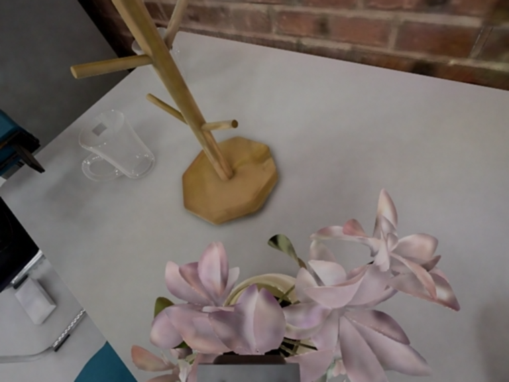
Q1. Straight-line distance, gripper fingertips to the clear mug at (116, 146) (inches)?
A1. ~14.1 inches

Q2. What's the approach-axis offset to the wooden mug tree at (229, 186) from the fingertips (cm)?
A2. ~25.4 centimeters

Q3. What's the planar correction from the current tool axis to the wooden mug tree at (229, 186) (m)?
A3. left by 0.038 meters, up by 0.086 meters

